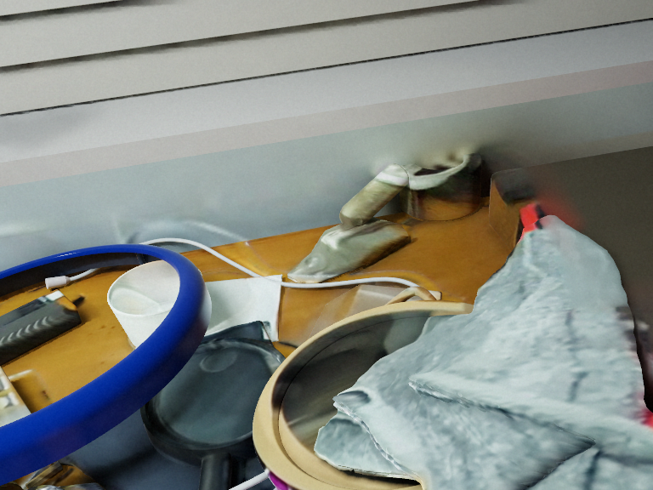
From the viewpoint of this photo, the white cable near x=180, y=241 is 0.548 m away.
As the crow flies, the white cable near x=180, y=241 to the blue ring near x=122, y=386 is 0.228 m.
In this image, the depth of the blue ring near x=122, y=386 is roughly 0.335 m.
